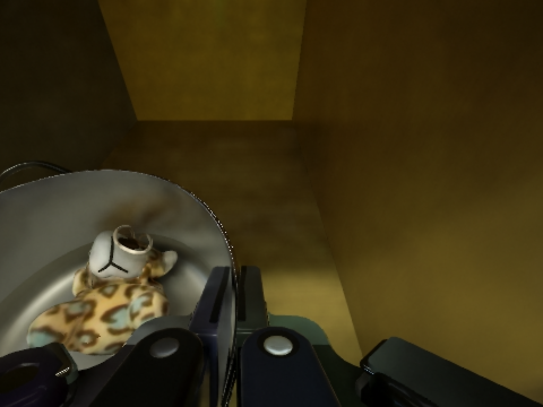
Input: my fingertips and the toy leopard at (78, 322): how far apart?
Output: 6.7 cm away.
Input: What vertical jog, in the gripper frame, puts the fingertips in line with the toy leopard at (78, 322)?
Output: It's 1.6 cm down.
